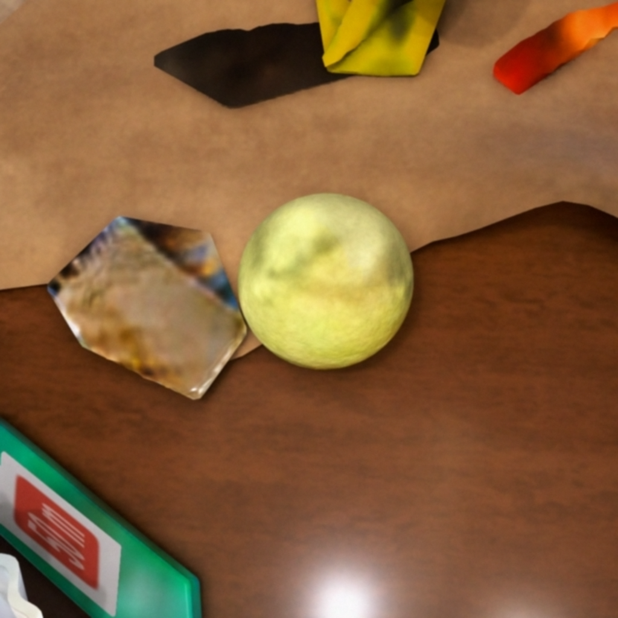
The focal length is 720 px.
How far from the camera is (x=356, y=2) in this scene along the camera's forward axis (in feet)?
1.031

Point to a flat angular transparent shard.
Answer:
[146,309]

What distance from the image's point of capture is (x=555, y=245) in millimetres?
293

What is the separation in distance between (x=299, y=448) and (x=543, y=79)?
0.614ft

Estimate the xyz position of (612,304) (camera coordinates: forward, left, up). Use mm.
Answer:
(283, -120, 2)

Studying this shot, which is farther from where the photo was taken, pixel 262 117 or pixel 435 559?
pixel 262 117

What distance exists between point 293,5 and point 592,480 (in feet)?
0.796

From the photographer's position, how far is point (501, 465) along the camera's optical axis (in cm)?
27.0

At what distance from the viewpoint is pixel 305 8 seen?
1.090ft

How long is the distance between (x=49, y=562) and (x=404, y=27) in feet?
0.858

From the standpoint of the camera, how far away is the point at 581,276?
288mm

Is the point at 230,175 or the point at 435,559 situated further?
the point at 230,175

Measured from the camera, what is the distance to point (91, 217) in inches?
12.66

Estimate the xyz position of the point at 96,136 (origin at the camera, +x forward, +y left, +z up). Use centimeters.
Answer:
(33.4, 9.9, 8.1)

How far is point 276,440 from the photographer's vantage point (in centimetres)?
28.4

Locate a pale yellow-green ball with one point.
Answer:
(308,308)

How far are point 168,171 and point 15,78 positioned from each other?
0.098 metres

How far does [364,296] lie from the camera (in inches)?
9.47
